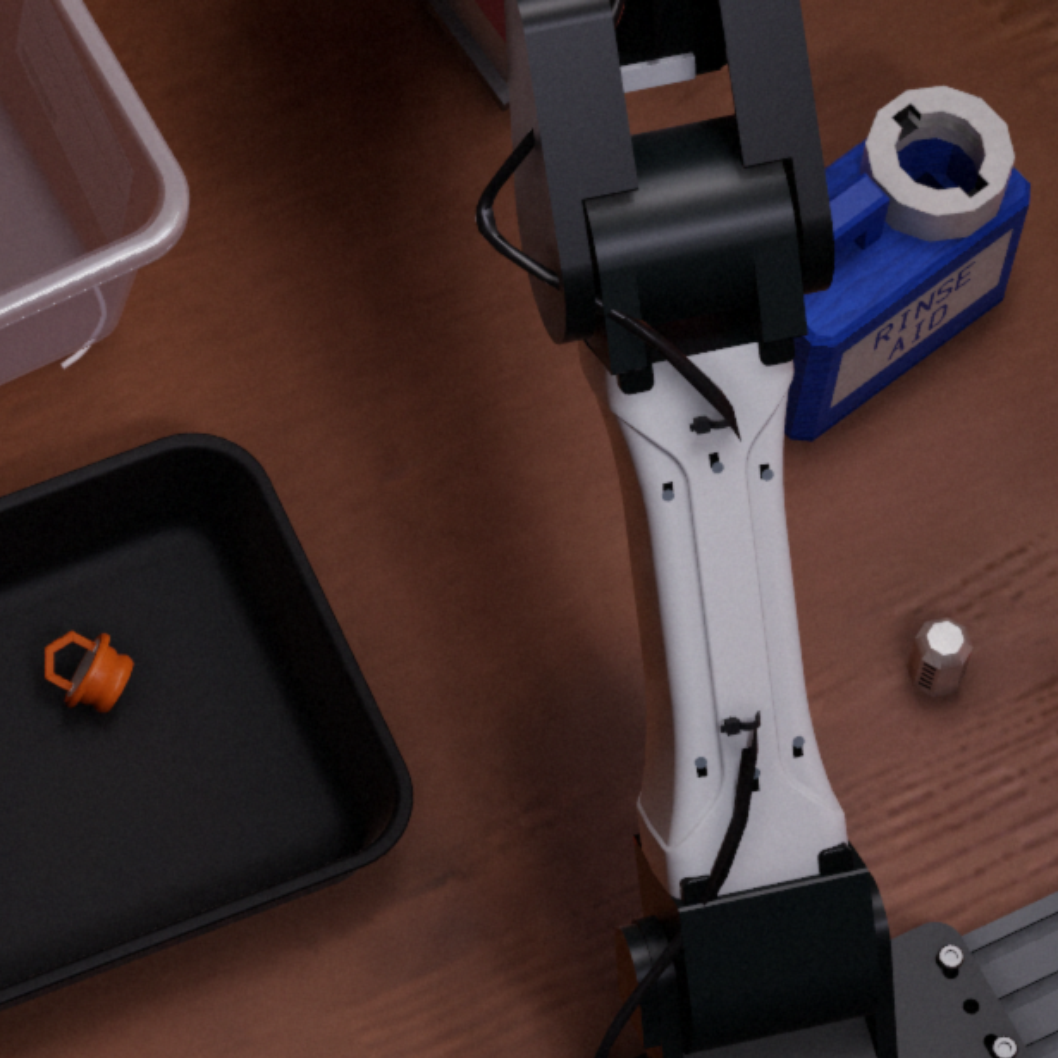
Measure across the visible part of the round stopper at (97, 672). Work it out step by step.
Real size ≈ 3.2 cm
Endpoints: (44, 669), (130, 674)
Apparent size = √((130 − 44)² + (674 − 669)²) = 86 px
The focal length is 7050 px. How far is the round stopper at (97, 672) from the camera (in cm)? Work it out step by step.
Distance = focal length × real size / apparent size = 7050 × 3.2 / 86 = 262.3 cm
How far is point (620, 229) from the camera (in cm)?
225.7
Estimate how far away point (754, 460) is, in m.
2.30
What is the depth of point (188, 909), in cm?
253.9
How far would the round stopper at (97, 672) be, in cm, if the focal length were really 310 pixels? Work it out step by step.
Distance = focal length × real size / apparent size = 310 × 3.2 / 86 = 11.5 cm
